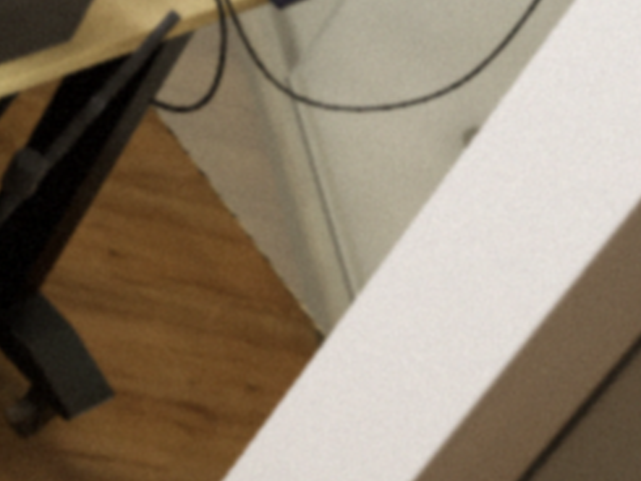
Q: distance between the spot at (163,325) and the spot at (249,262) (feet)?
0.7

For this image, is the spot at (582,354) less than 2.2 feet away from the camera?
No

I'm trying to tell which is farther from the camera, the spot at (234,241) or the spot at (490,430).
spot at (234,241)

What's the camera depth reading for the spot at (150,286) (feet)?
9.9

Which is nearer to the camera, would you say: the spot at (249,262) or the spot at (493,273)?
spot at (493,273)

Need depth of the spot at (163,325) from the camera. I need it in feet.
9.7

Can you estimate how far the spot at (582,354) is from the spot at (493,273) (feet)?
0.2

